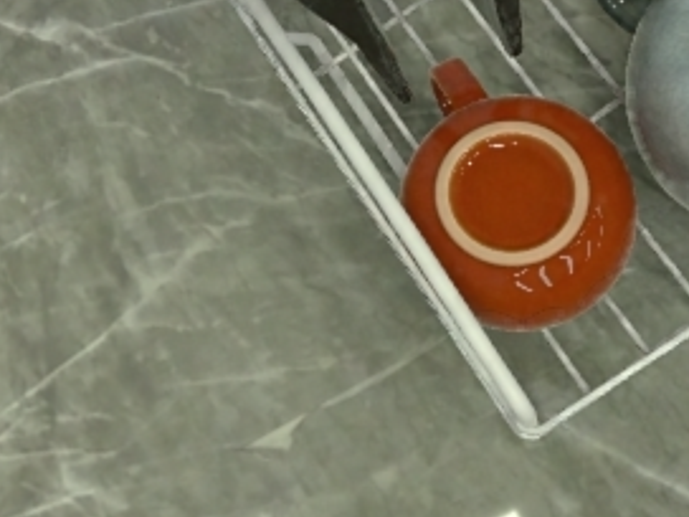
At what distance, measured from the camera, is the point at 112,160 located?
0.48m

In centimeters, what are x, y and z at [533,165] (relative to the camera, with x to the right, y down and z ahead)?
(6.3, -3.1, 33.1)

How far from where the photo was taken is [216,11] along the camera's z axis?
48.2 cm

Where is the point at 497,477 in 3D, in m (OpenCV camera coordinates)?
(0.063, 0.089, 0.414)

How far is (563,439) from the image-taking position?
0.41 m

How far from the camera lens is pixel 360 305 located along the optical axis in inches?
17.29

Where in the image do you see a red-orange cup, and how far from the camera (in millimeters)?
(492, 168), 334 millimeters

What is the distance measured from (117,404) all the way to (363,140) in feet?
0.53

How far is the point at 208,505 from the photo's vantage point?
0.43m

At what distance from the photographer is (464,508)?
0.41 metres

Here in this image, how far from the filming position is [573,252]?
12.72 inches

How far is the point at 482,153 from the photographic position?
335mm
